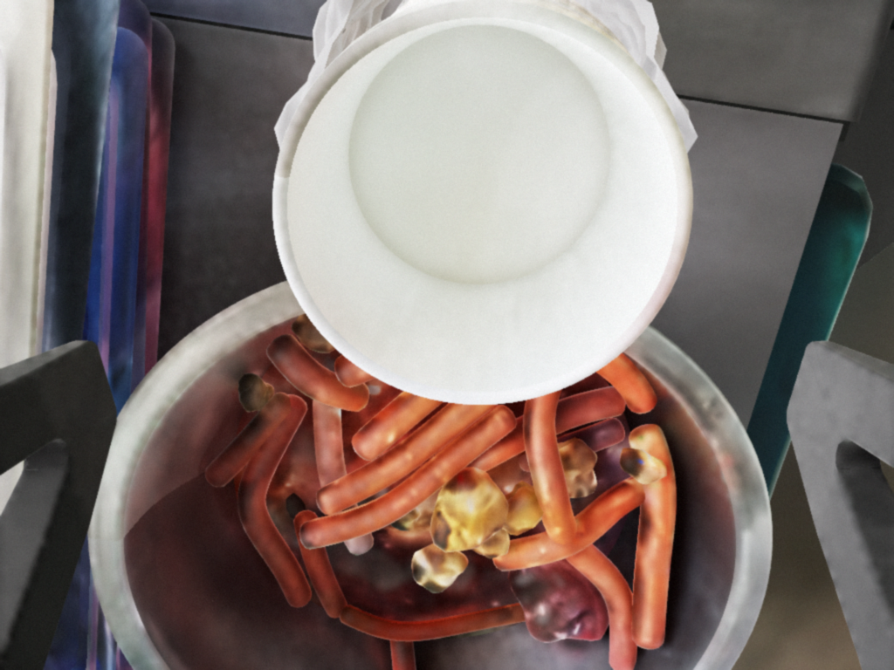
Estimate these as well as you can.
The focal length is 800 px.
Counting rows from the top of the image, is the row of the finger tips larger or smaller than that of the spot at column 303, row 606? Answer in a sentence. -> The row number is smaller for the finger tips.
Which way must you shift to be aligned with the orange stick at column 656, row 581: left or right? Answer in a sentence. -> The lateral correction needed for the orange stick at column 656, row 581 is to the right.
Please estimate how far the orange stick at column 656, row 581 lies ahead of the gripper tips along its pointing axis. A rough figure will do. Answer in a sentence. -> Measured along the approach axis, the fingertips are short of the orange stick at column 656, row 581 by 22 centimetres.
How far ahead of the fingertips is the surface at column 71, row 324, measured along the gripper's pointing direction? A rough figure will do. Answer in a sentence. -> The remaining forward travel before the fingers are even with the surface at column 71, row 324 is 24 centimetres.
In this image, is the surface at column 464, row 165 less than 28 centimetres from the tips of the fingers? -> yes
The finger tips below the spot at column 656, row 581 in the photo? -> No.
